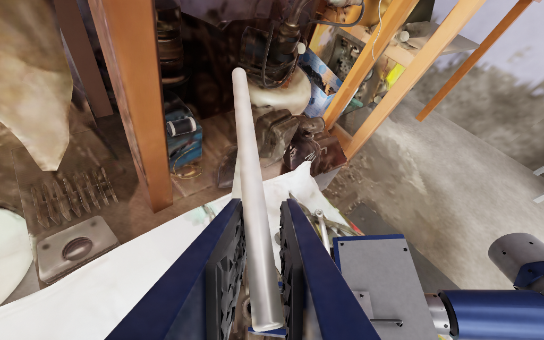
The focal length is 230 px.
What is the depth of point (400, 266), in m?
0.249
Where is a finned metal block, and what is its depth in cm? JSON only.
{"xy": [63, 204], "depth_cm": 51.5}
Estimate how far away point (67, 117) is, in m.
0.257
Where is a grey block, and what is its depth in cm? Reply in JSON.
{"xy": [280, 135], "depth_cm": 64.6}
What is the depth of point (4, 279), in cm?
58.0
